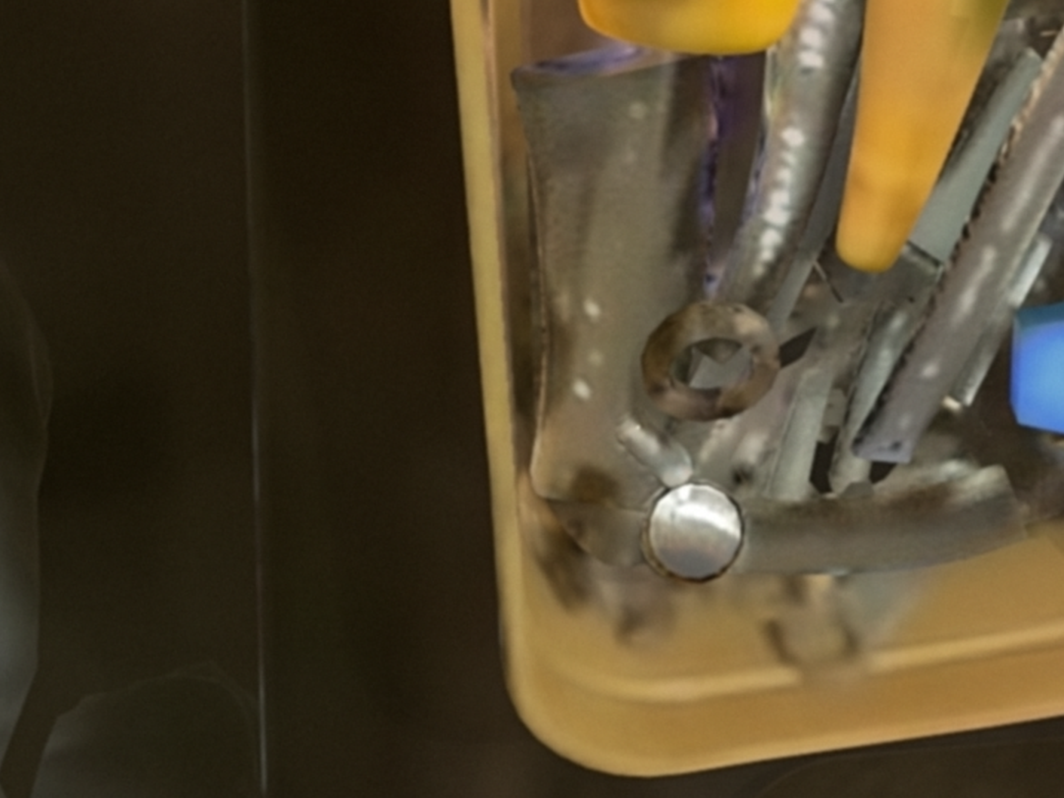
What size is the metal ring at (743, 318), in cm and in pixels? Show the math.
True size ≈ 2.2 cm
Edges: (642, 369), (778, 352)
Size in the image = √((778 - 642)² + (369 - 352)²) = 137 px
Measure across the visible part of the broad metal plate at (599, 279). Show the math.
True size ≈ 2.6 cm
Edges: (541, 282), (707, 274)
Size in the image = √((707 - 541)² + (282 - 274)²) = 166 px
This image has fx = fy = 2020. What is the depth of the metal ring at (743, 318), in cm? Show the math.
Depth = focal length × true size / size in the image = 2020 × 2.2 / 137 = 32.4 cm
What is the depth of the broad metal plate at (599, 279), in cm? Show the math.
Depth = focal length × true size / size in the image = 2020 × 2.6 / 166 = 31.6 cm
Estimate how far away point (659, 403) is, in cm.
31.9
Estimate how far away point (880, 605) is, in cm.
36.0
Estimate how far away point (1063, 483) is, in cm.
36.6
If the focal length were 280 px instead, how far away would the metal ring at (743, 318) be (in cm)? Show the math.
Depth = focal length × true size / size in the image = 280 × 2.2 / 137 = 4.5 cm
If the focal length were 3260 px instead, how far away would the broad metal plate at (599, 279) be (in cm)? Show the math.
Depth = focal length × true size / size in the image = 3260 × 2.6 / 166 = 51.1 cm
